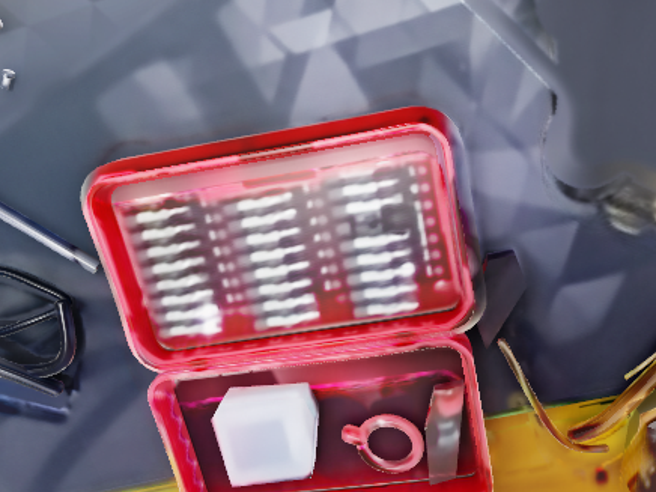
Where along the depth axis is the flat grey strip at 449,406, counting from the camera? Its depth is about 28.2 cm.
Quick one: depth of the surface at 387,310? Somewhere near 26.8 cm.
How much farther off is the surface at 175,262 than the surface at 637,190? The surface at 175,262 is 3.7 cm farther back.
The small white box at 279,431 nearer to the lens than the surface at 586,130? True or false? False
From where this photo was taken, how far away is the surface at 542,280? Looks like 26.2 cm.
In this picture, how far from the camera is the surface at 509,74? About 23.2 cm.
